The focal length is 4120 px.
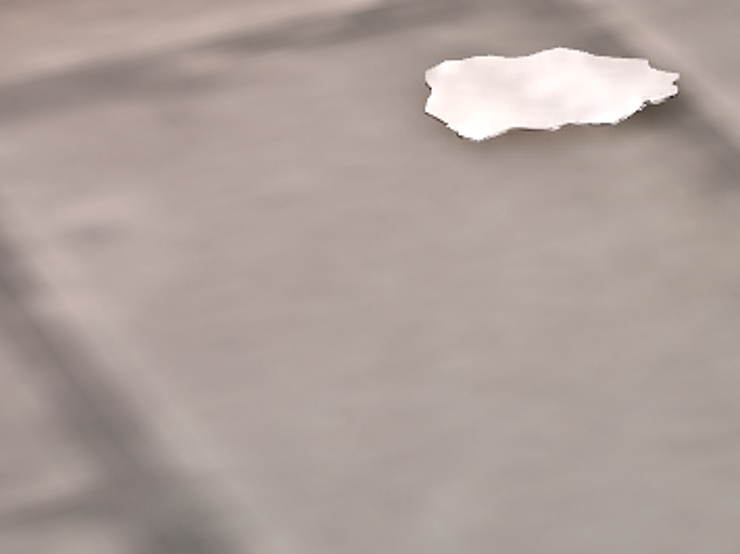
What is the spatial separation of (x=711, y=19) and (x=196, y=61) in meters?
0.073

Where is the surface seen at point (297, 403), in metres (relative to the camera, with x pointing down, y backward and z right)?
(0.015, -0.492, -0.009)

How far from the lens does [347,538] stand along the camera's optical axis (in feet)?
1.531

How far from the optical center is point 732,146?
545mm

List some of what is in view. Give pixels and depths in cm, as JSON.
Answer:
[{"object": "white paper scrap", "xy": [515, 86], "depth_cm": 55.6}]

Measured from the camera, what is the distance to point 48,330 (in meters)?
0.507

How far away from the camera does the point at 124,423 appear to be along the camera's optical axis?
0.488 m

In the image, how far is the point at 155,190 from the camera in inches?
21.13

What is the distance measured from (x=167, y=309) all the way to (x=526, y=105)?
6.7cm

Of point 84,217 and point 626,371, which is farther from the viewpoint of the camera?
point 84,217

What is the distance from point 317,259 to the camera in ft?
1.709

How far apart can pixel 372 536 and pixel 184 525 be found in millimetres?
22

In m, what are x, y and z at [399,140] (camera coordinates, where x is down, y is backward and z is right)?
(-0.018, -0.548, 0.004)

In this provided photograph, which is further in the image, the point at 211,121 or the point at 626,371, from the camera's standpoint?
the point at 211,121

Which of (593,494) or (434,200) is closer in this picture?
(593,494)

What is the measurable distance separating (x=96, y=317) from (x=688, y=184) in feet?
0.269

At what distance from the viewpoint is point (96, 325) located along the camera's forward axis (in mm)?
507

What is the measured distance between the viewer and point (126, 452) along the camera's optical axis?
483 millimetres
